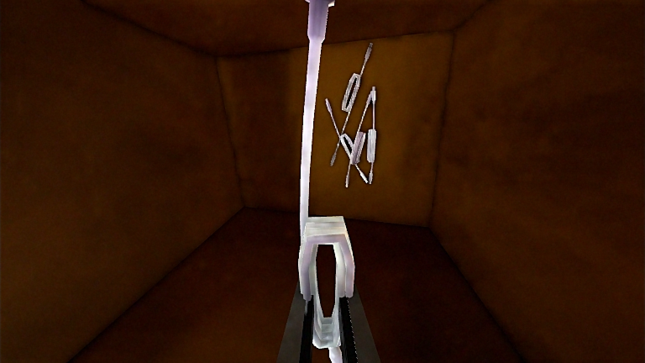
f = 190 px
Tell me the distance from the viewpoint to the white hank at pixel x=351, y=103. In cm, please. -> 40.2 cm
Which has the larger distance to the camera, the point at x=202, y=249 or the point at x=118, y=107? -> The point at x=202, y=249
Of the two, the point at x=264, y=202 and the point at x=279, y=122, which one is farther back? -> The point at x=264, y=202
